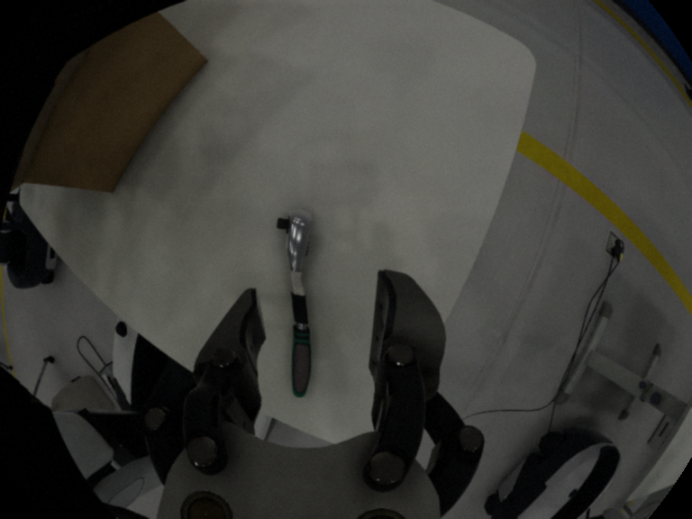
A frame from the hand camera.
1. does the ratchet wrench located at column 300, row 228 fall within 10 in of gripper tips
Yes.
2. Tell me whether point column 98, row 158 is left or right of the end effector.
It's left for point column 98, row 158.
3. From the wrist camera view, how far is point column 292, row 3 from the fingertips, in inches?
Distance is 15.4 in.
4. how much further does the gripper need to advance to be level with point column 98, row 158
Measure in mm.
Still 167 mm.
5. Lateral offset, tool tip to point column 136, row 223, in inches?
Close to 10.8 in left.
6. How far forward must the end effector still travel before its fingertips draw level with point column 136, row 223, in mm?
Roughly 174 mm.
